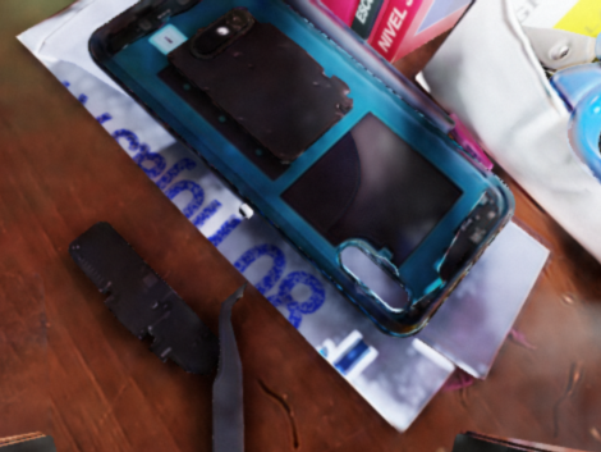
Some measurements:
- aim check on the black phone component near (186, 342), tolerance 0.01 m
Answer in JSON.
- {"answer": false}
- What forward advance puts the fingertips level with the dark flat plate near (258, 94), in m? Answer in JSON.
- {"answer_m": 0.117}
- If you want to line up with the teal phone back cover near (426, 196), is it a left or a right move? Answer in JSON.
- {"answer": "right"}
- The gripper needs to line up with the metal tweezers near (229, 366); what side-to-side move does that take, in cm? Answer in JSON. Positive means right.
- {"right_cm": -1.0}
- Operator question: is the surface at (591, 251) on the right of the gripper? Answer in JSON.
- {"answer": true}
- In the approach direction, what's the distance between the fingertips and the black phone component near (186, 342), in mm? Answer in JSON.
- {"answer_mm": 56}
